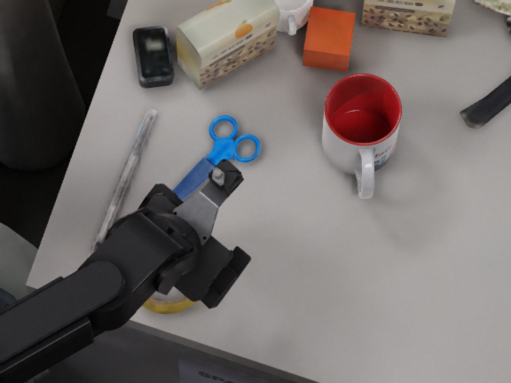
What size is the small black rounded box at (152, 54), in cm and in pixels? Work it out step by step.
True size ≈ 6.8 cm
Edge pixels: (149, 26), (157, 86)
Apparent size = √((157 − 149)² + (86 − 26)²) = 61 px
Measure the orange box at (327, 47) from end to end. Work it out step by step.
True size ≈ 6.8 cm
Edge pixels: (324, 69), (333, 9)
Apparent size = √((333 − 324)² + (69 − 9)²) = 61 px
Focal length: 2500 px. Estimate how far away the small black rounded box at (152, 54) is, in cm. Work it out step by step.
Depth = focal length × true size / apparent size = 2500 × 6.8 / 61 = 278.7 cm
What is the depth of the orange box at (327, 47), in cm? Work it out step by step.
Depth = focal length × true size / apparent size = 2500 × 6.8 / 61 = 278.7 cm
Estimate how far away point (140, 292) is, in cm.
242.2
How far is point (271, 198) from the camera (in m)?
2.708
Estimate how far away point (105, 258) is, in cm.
241.6
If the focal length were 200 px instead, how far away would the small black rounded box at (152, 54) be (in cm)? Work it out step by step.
Depth = focal length × true size / apparent size = 200 × 6.8 / 61 = 22.3 cm
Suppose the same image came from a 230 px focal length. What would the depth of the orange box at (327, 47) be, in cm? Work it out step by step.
Depth = focal length × true size / apparent size = 230 × 6.8 / 61 = 25.6 cm
